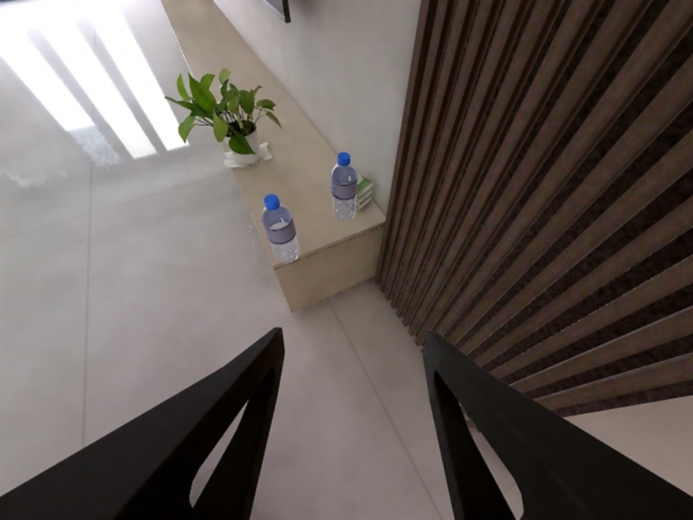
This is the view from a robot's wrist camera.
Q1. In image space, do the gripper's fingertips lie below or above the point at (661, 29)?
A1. In the photo, the gripper's fingertips are below the point at (661, 29).

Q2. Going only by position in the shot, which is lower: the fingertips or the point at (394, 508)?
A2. In the shot, the point at (394, 508) appears lower than the fingertips.

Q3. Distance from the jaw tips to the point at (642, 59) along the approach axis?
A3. 18.9 cm or so.

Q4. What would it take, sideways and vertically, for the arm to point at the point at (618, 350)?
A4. Move 30.4 cm right and 15.8 cm down to align with the point at (618, 350).

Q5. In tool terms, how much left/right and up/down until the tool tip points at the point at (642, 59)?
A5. Roughly 22.6 cm right and 12.0 cm up.

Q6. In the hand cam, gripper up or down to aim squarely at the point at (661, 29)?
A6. It has to go up to point at the point at (661, 29).

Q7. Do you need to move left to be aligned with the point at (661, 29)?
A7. no

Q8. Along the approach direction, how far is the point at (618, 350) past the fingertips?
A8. 15.9 cm from the fingertips.

